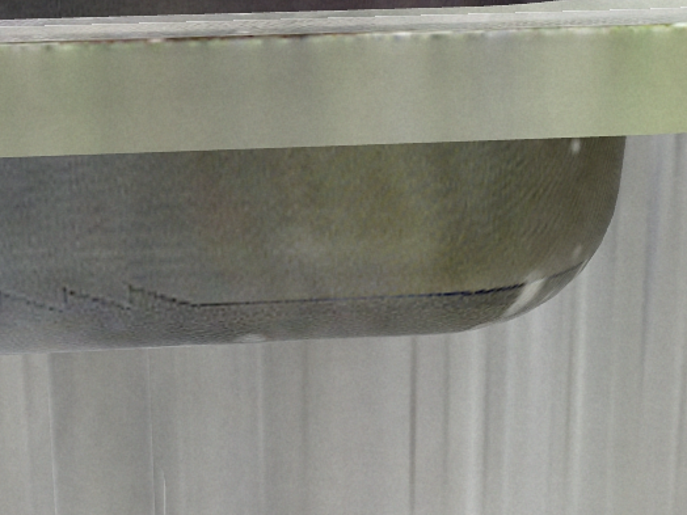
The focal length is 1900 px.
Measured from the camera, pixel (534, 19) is 50.4 cm away.
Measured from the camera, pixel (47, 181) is 57.9 cm away.
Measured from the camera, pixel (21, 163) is 57.6 cm away.
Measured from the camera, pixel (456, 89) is 49.8 cm away.
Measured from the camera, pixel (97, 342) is 62.0 cm away.
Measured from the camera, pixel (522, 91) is 50.0 cm away.
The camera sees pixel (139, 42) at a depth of 48.7 cm.
